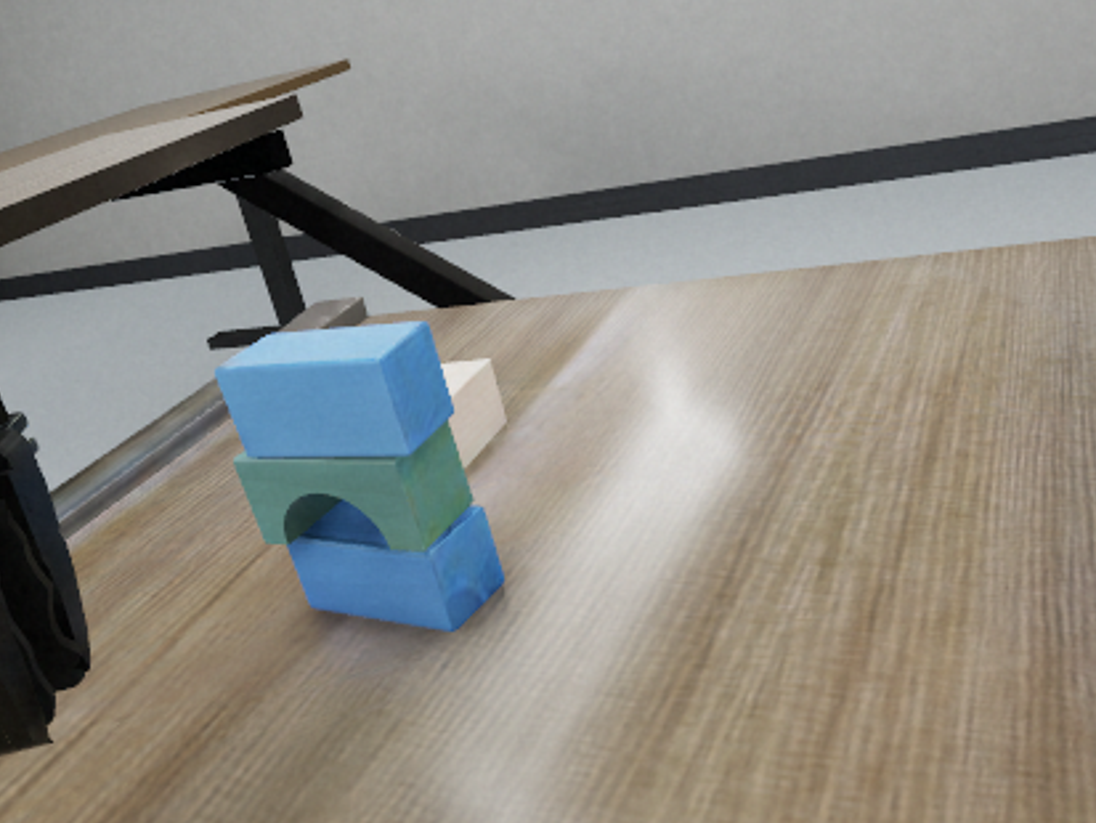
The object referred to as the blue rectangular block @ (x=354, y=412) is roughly 0.064 m long.
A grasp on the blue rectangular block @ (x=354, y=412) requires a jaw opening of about 0.038 m.
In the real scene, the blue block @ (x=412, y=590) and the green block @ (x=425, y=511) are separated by 0.027 m, point to point.
